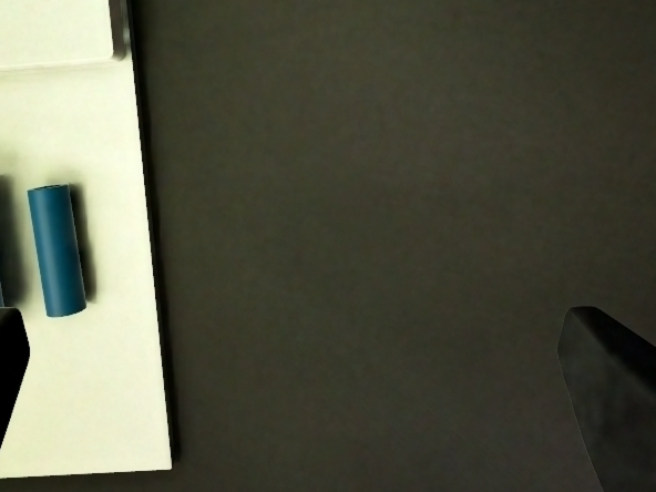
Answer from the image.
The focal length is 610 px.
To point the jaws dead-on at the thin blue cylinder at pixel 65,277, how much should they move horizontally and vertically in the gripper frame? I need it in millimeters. Left 88mm, then down 75mm
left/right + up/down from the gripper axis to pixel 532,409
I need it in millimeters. Right 95mm, then down 133mm
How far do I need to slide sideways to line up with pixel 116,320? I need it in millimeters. Left 73mm
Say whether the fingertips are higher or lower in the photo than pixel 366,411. Higher
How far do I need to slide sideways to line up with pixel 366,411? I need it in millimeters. Right 28mm
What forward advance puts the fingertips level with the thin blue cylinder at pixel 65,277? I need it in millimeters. 113mm
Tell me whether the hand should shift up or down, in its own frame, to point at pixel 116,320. Down
